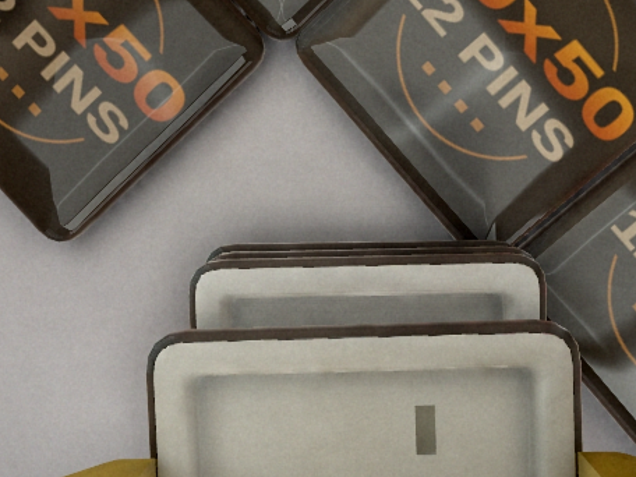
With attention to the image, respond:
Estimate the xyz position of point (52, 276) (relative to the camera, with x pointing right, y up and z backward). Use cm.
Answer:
(-4.7, -0.7, -13.9)

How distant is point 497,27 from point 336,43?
2.6cm

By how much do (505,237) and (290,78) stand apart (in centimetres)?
4.5

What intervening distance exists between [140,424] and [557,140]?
8.7 centimetres

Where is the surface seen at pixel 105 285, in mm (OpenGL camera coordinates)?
(-38, -8, -139)

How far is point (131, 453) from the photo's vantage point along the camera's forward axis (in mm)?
140

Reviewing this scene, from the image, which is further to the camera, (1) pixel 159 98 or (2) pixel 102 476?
(1) pixel 159 98

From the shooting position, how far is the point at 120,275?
0.454ft

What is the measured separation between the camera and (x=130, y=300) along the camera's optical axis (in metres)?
0.139

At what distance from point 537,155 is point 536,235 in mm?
13

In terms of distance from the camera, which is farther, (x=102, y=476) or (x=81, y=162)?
(x=81, y=162)

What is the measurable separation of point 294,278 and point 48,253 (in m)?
0.053

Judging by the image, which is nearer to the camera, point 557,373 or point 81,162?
point 557,373

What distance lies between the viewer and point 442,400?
3.66 inches

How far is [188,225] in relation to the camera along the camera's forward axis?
0.137 meters

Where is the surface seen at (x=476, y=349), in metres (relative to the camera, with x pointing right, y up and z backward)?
(0.018, -0.013, -0.089)

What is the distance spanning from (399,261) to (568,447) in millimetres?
34

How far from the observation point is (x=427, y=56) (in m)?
0.126

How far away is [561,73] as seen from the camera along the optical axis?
125 mm

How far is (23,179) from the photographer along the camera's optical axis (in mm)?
132

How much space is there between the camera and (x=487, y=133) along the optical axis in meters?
0.126
